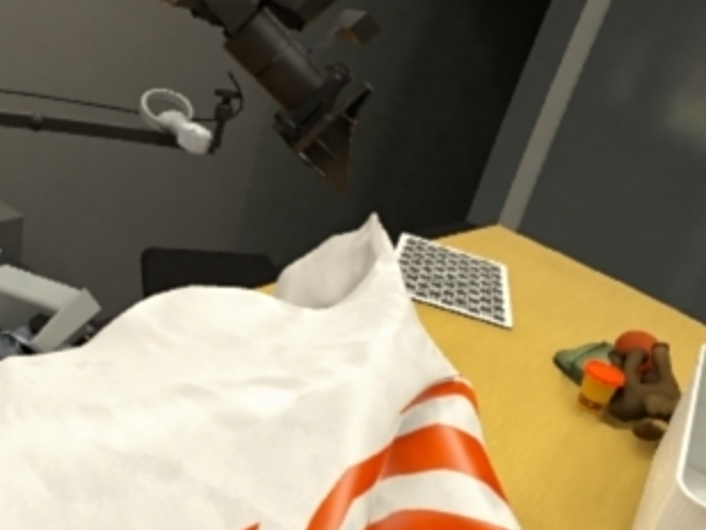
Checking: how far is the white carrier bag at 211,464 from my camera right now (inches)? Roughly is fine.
about 10 inches
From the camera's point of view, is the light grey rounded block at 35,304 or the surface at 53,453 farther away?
the light grey rounded block at 35,304
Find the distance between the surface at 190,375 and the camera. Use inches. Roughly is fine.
about 12 inches
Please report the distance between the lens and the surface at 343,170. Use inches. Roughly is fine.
about 28 inches
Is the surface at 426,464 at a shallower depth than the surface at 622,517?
yes
